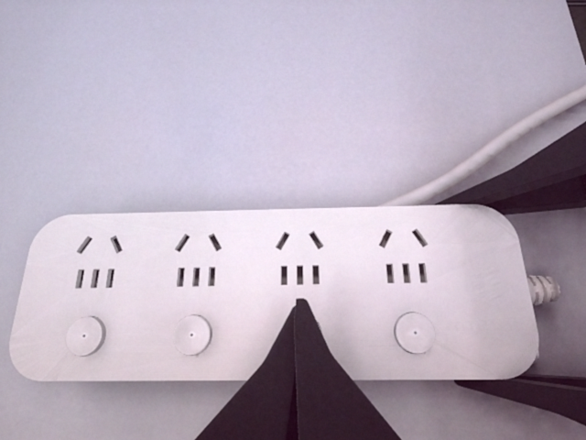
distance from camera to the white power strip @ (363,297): 0.14m
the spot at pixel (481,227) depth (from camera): 0.14m
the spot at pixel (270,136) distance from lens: 0.20m
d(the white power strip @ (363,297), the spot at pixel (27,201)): 0.18m
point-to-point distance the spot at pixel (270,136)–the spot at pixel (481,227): 0.11m
